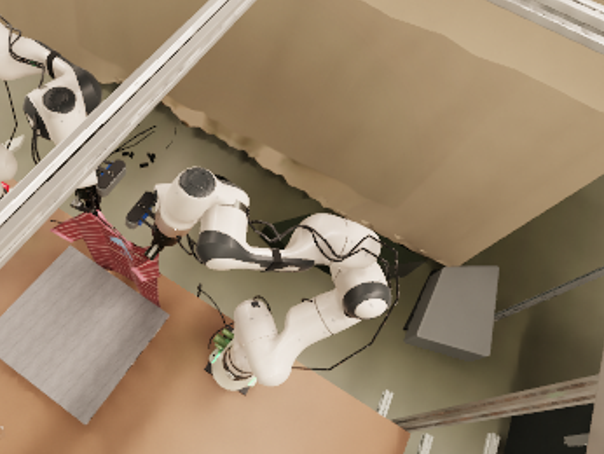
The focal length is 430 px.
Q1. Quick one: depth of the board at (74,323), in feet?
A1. 4.1 feet

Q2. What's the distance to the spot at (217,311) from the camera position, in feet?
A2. 5.2 feet

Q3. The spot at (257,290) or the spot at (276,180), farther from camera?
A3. the spot at (276,180)

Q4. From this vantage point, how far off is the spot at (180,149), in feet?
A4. 9.3 feet

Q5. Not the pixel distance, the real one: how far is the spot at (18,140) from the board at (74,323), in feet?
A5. 5.7 feet

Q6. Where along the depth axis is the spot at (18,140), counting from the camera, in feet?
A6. 7.8 feet

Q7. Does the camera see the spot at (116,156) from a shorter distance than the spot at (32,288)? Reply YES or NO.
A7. NO

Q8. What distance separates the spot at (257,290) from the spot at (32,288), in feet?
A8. 4.6 feet

